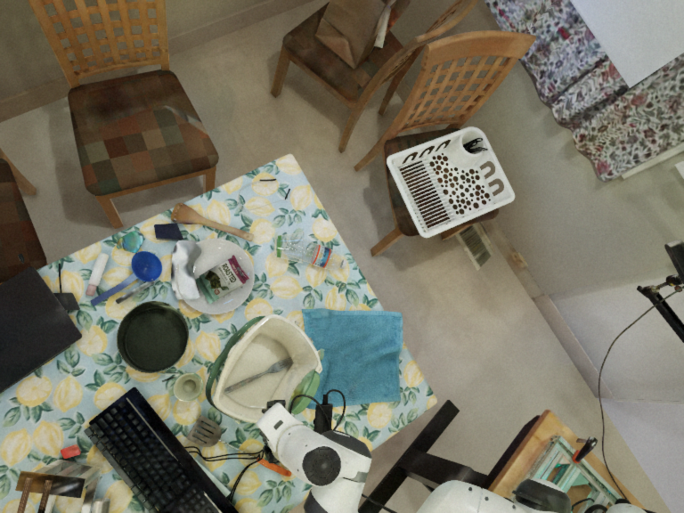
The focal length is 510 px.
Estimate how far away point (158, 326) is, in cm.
142.6
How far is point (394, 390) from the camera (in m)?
1.55
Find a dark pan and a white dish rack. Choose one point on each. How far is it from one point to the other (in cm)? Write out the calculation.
Dark pan: at (141, 330), depth ≈ 141.2 cm
White dish rack: at (394, 162), depth ≈ 196.8 cm
Difference in the image plane ≈ 94.0 cm
Depth difference = 196.8 - 141.2 = 55.6 cm
Distance = sqrt(difference in the image plane^2 + depth difference^2) = sqrt(94.0^2 + 55.6^2) = 109.2 cm
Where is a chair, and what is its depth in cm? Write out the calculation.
Pixel: (133, 144)
Opposite edges: (70, 115), (177, 78)
Apparent size = sqrt((177 - 70)^2 + (115 - 78)^2) = 113 px
Physical size ≈ 39.6 cm
Distance from the camera = focal length * physical size / apparent size = 510 * 39.6 / 113 = 178.7 cm
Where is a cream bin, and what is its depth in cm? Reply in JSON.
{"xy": [266, 335], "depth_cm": 148.9}
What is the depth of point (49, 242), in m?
2.09
